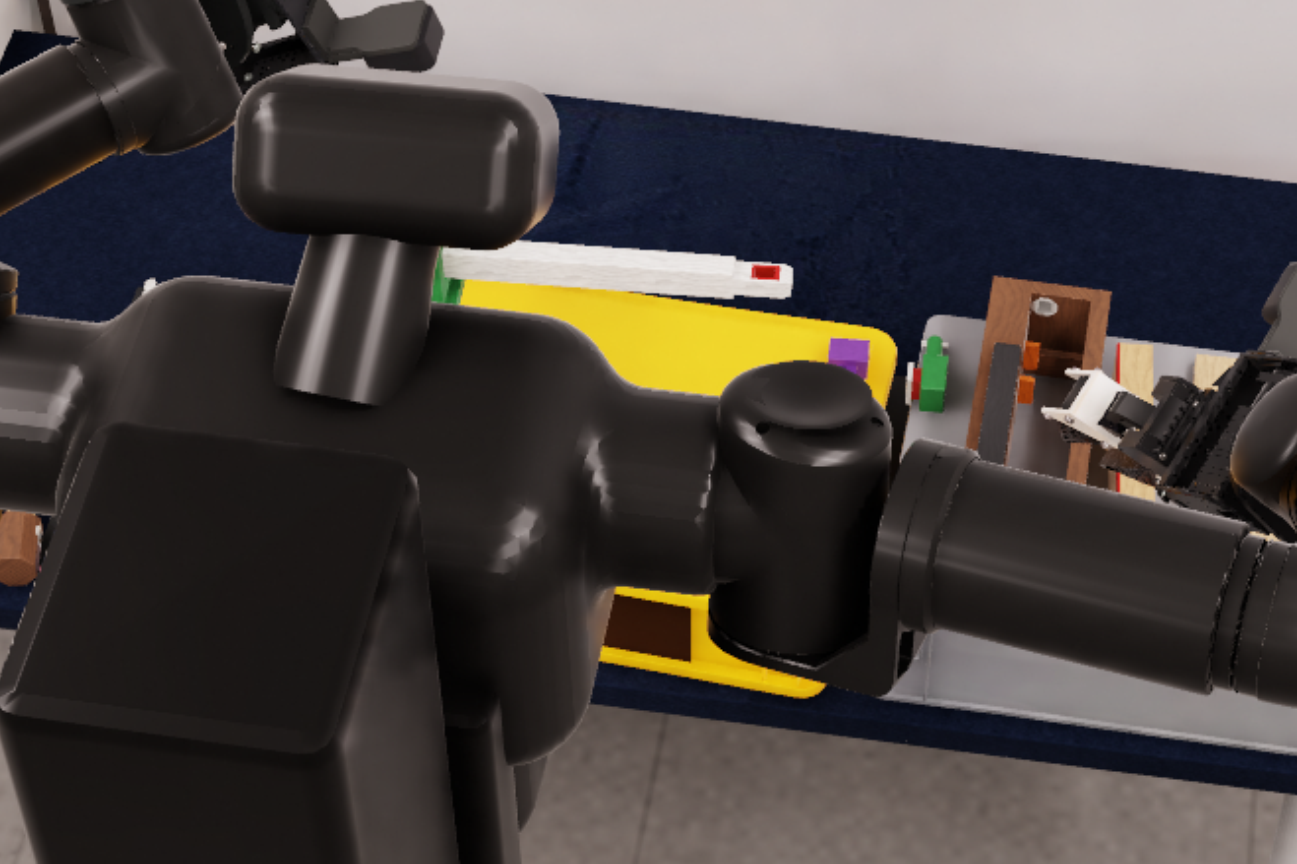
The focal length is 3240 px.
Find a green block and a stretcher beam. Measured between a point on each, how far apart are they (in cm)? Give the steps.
Green block: at (918, 384), depth ≈ 240.1 cm
Stretcher beam: at (683, 282), depth ≈ 225.5 cm
Difference in the image plane ≈ 18.7 cm
Depth difference = 240.1 − 225.5 = 14.6 cm
Total distance = √(difference in the image plane² + depth difference²) = √(18.7² + 14.6²) = 23.7 cm
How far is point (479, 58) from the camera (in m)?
2.844
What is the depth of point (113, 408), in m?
1.566
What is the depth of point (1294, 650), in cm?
149.9
